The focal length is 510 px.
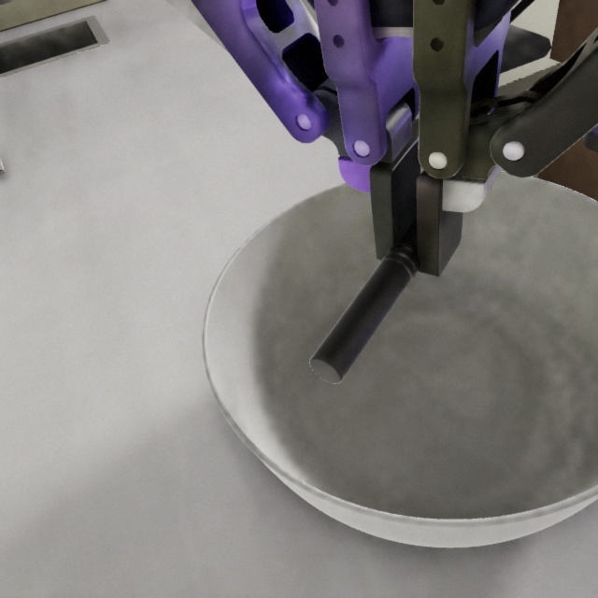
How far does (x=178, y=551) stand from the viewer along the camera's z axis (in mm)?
205

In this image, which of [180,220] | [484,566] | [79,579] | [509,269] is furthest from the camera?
[180,220]

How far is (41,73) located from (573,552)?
2.533 ft

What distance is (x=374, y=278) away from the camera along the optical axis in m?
0.154

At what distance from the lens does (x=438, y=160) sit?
0.428 ft

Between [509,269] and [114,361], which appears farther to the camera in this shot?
[114,361]

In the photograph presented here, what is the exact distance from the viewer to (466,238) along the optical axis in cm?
25.9

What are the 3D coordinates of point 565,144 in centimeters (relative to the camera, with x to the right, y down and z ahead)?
(5.8, -3.4, 11.1)

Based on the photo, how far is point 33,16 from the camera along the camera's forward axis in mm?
915

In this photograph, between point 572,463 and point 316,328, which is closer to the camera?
point 572,463

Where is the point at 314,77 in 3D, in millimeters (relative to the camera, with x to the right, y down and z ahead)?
(5, -69, 157)

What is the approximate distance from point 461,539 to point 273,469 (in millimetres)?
57

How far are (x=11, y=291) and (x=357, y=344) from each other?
0.297 meters

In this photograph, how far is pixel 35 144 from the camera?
20.35 inches

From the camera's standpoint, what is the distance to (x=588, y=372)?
0.699 ft

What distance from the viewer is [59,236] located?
0.386 meters

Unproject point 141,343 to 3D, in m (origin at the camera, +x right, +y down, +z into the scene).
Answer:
(-0.090, 0.025, 0.291)

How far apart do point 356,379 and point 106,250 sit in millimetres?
216

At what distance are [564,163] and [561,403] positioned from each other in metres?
1.600

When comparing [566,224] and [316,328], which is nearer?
[566,224]

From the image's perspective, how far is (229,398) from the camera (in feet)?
0.609

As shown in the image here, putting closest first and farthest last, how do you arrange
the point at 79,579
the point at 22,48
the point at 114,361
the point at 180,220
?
the point at 79,579
the point at 114,361
the point at 180,220
the point at 22,48

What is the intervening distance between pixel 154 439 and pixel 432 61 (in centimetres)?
20.4
